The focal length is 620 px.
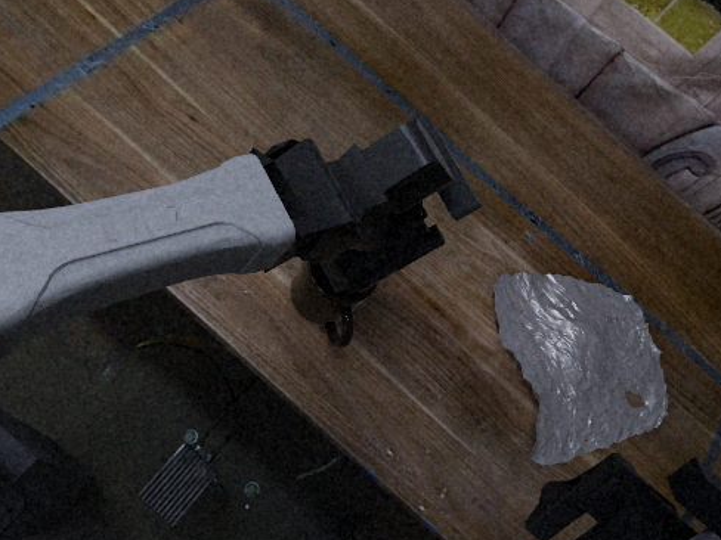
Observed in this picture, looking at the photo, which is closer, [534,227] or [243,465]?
[534,227]

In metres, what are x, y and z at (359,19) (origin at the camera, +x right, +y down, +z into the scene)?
(-0.001, -0.405, 0.997)

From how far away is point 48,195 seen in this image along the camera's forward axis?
5.181 ft

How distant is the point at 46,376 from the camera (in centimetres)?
143.8

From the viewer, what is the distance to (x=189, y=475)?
1.132 m

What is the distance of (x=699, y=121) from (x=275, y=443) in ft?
3.804

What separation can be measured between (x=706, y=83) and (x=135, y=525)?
1433mm

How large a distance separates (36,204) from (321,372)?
44.97 inches

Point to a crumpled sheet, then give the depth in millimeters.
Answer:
[588,366], 895 millimeters

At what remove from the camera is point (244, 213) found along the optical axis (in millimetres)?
368

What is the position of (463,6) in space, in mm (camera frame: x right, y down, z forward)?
(179, -461, 1080)

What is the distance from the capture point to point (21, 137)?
76.2 centimetres

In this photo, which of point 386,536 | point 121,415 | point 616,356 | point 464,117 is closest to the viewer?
point 616,356

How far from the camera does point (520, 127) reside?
1027mm

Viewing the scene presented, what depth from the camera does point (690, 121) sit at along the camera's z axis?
1020 mm

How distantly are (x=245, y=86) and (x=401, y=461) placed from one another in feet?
1.847

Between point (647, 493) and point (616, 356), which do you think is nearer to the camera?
point (647, 493)

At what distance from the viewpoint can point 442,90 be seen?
1001 millimetres
